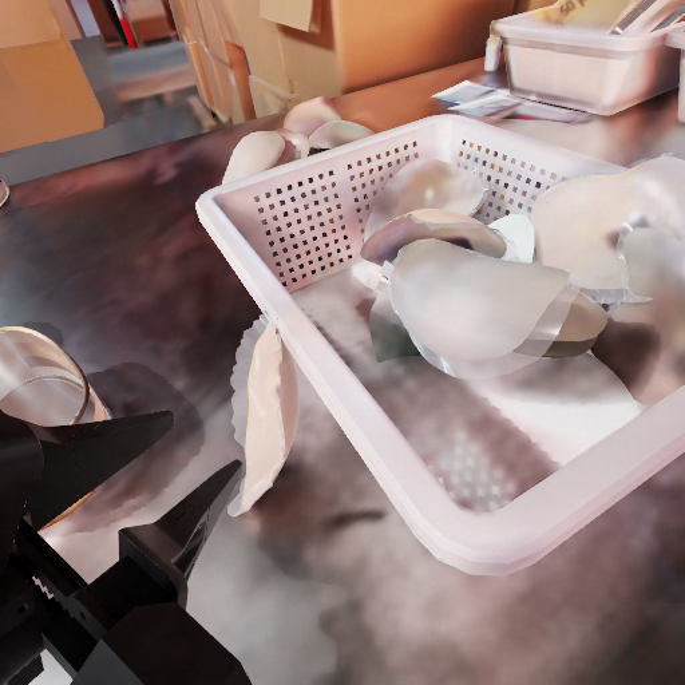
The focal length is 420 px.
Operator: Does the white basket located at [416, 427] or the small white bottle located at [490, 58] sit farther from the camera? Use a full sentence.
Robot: Checking the white basket located at [416, 427] against the small white bottle located at [490, 58], the farther from the camera turns out to be the small white bottle.
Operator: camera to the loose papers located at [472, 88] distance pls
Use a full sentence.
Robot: From the viewpoint of this photo, the loose papers located at [472, 88] are 36.7 inches away.
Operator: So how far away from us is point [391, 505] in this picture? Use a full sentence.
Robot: Seen from the camera, point [391, 505] lies at a depth of 11.6 inches.
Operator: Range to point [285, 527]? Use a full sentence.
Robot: Seen from the camera, point [285, 527] lies at a depth of 11.5 inches.
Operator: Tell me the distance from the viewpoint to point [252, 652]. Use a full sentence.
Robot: The camera sees point [252, 652] at a depth of 9.5 inches.
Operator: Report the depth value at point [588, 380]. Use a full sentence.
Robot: The scene depth at point [588, 380] is 13.6 inches.
